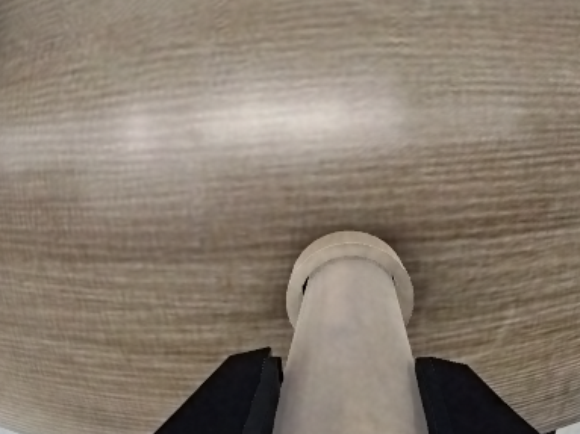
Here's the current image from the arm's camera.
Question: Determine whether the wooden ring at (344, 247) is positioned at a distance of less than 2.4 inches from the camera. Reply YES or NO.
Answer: NO.

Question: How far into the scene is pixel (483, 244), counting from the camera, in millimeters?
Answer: That's 135 millimeters.

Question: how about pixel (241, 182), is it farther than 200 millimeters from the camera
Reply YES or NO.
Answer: NO.

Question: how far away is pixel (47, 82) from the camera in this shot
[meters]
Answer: Approximately 0.140 meters.

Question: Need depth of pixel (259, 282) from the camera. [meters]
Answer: Roughly 0.146 meters from the viewpoint.

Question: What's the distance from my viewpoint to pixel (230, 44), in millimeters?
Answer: Pixel (230, 44) sits about 130 millimeters away.

